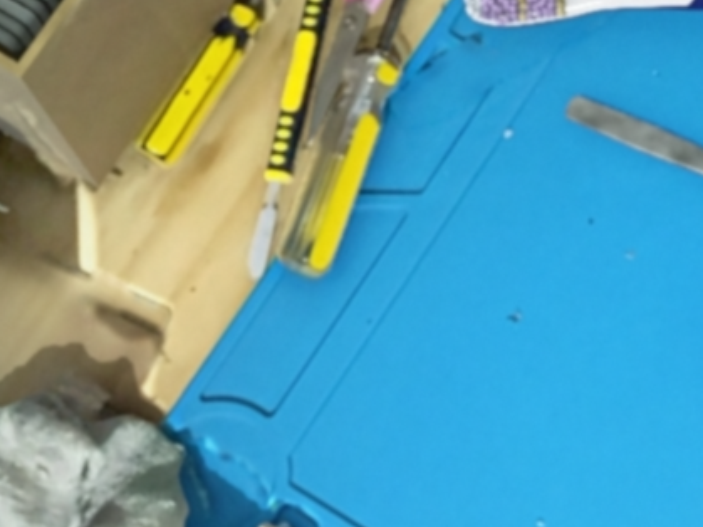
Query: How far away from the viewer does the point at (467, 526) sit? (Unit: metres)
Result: 0.859 metres.
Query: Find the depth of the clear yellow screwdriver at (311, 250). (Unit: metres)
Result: 0.877 metres.
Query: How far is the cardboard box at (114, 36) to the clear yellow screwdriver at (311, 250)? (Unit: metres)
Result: 0.097 metres.
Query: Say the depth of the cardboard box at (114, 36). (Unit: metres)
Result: 0.866 metres.
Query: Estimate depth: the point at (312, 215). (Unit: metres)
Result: 0.880 metres.
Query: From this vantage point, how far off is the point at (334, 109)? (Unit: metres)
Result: 0.893 metres.
